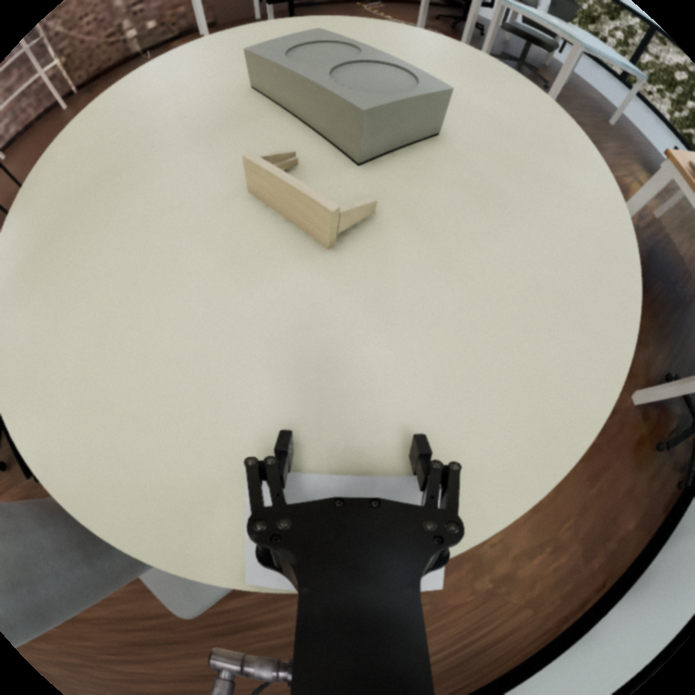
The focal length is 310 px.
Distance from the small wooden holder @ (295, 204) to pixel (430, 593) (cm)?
113
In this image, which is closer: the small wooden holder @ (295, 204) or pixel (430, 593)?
small wooden holder @ (295, 204)
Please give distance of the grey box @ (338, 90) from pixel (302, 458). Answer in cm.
30
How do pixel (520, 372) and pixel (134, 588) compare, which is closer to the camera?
pixel (520, 372)
